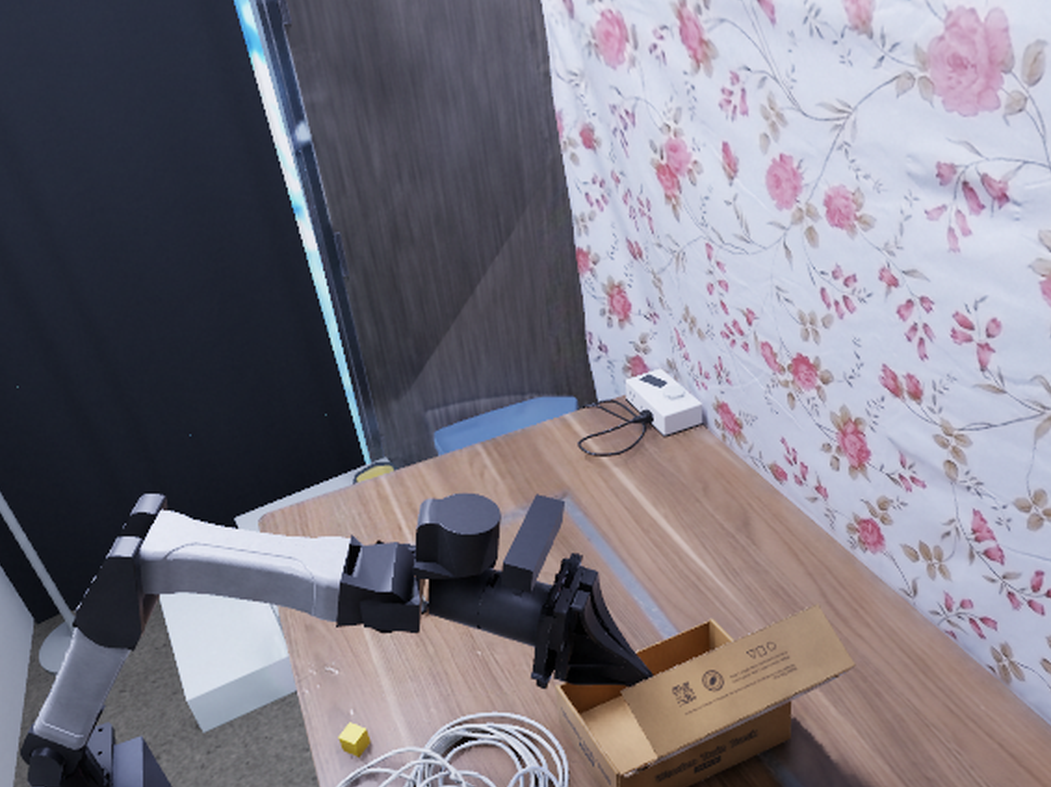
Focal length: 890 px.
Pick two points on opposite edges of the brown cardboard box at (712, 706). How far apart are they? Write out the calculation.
Real span ≈ 15.6 cm
Opposite edges: (678, 633), (739, 762)
Span in the image = √((739 − 678)² + (762 − 633)²) = 143 px
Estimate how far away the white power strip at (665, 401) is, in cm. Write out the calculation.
Real span ≈ 9.5 cm
Opposite edges: (636, 411), (690, 393)
Span in the image = √((690 − 636)² + (411 − 393)²) = 57 px
Distance from the camera = focal length × real span ÷ span in the image = 890 × 9.5 ÷ 57 = 148.3 cm
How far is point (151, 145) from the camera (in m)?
2.161
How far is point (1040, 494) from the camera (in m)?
0.832
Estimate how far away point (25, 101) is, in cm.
204.6
